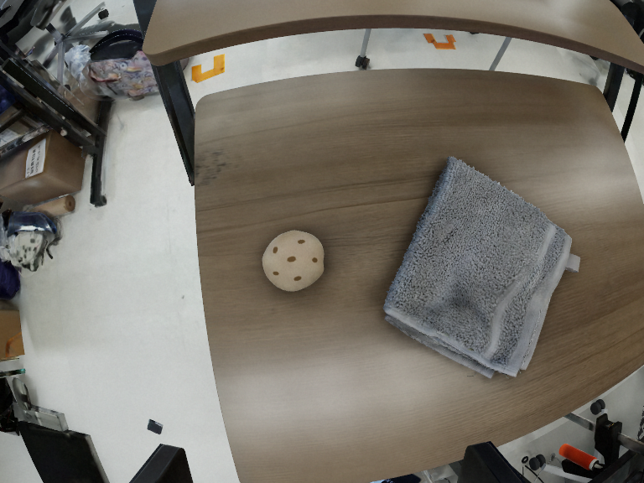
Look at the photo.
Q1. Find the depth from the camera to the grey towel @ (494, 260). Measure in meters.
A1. 0.256 meters

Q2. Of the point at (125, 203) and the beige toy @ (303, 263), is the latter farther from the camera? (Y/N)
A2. N

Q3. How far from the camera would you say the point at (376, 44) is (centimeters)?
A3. 115.1 centimeters

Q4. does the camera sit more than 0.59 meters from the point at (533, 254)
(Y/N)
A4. N

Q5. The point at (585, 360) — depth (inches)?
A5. 10.2 inches

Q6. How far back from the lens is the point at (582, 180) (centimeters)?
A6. 29.6 centimeters

